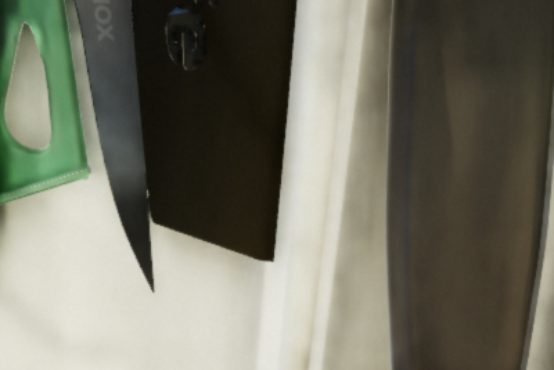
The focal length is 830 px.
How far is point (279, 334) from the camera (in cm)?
15.7
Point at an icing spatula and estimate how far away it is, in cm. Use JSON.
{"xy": [467, 87], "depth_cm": 14.1}
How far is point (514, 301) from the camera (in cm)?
15.1
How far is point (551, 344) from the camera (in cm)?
20.5
